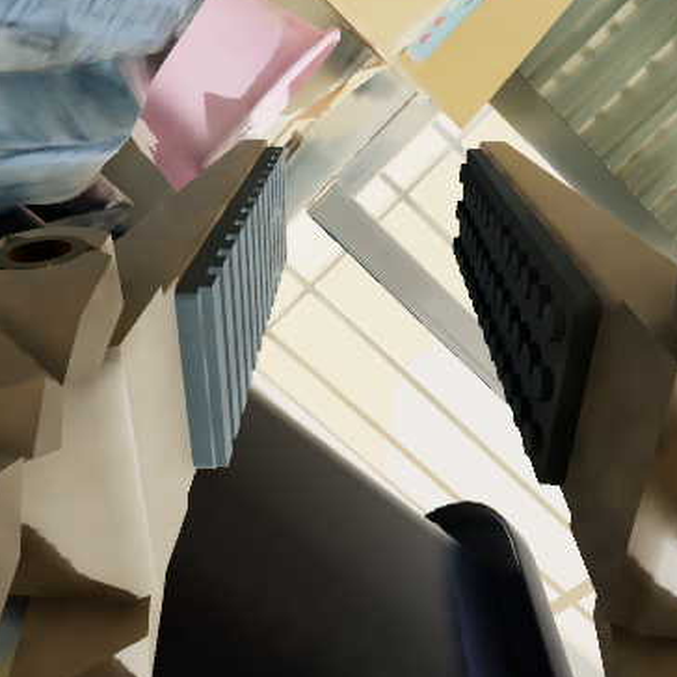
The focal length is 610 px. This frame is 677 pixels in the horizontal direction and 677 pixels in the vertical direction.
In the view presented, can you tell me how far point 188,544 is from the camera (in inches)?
7.14

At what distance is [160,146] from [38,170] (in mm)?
230

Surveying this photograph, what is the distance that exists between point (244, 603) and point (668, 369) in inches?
6.62

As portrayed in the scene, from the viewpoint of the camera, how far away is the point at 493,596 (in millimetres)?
295

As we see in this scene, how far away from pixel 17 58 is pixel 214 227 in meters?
0.147

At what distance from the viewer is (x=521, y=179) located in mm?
75

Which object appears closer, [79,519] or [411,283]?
[79,519]

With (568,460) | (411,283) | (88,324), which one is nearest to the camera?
(88,324)

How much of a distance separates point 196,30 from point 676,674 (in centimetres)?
41.3

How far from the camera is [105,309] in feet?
0.119

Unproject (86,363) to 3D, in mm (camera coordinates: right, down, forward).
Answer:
(-13, 1, 32)

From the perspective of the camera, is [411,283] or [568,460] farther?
[411,283]

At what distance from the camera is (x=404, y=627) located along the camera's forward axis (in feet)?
0.754

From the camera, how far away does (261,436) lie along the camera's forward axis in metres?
0.245

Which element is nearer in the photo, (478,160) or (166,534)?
(166,534)

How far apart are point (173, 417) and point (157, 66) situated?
269 millimetres

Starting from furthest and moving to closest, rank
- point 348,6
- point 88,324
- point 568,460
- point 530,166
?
1. point 348,6
2. point 530,166
3. point 568,460
4. point 88,324

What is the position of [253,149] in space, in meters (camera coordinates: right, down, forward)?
(-0.013, -0.028, 0.089)

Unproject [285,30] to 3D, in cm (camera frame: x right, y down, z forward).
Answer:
(-3.5, -20.6, 39.3)

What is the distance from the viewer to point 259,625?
0.181m

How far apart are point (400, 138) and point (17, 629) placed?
0.651 meters

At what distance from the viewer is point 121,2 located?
193 millimetres

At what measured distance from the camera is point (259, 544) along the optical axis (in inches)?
8.00
